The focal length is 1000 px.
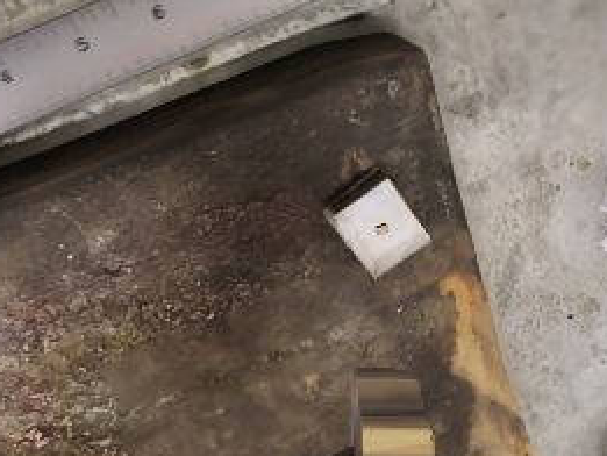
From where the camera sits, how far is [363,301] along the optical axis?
0.341 metres

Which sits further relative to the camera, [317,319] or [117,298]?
[317,319]

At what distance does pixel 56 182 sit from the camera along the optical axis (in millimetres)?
299

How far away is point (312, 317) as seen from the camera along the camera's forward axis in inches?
13.33

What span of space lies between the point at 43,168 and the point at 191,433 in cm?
10.5

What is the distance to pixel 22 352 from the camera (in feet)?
1.037

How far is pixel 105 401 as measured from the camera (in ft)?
1.089

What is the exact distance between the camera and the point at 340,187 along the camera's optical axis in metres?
0.324

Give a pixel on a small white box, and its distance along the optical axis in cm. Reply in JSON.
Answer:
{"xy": [359, 203], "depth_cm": 31.7}

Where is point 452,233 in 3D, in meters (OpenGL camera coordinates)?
(0.050, -0.002, -0.340)

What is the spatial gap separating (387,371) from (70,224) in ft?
0.370

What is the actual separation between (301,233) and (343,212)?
18mm

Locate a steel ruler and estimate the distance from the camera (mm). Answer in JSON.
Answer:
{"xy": [187, 19], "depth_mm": 317}

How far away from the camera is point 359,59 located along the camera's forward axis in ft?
1.013

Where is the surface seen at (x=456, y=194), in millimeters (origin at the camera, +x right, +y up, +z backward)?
(51, 11, -335)

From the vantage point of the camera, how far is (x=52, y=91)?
0.314m

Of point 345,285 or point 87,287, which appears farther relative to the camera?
point 345,285

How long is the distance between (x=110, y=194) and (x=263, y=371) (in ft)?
0.273
